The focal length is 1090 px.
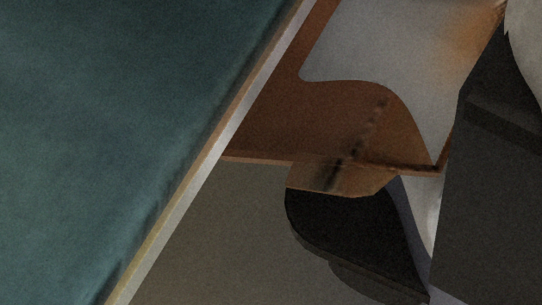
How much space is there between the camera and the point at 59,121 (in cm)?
62.7

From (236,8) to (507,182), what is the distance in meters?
0.20

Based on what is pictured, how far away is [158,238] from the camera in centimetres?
62.0

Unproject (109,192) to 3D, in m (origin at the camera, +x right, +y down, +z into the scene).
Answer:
(-0.090, 0.022, 0.606)

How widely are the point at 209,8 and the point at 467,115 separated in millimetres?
167

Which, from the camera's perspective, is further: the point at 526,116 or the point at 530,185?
the point at 530,185

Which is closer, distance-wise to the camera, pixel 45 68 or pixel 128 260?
pixel 128 260

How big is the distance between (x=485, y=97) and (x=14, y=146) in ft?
0.87

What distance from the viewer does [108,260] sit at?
0.59 meters

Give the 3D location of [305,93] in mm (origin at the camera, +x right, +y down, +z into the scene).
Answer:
(32, -54, 1003)

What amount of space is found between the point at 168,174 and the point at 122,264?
0.06m

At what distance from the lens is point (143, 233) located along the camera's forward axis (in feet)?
1.98

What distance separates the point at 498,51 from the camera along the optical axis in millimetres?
602

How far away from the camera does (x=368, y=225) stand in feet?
3.78

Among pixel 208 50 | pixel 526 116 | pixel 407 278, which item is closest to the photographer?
pixel 526 116

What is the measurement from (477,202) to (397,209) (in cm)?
41.9

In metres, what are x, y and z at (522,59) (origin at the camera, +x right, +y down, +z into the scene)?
(0.137, -0.051, 0.591)

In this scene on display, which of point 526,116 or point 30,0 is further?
point 30,0

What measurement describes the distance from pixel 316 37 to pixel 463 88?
0.42m

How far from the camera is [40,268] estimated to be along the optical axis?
0.59 metres

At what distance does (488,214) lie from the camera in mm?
739

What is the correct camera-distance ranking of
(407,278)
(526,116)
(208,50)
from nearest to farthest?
(526,116), (208,50), (407,278)

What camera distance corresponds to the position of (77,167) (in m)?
0.61
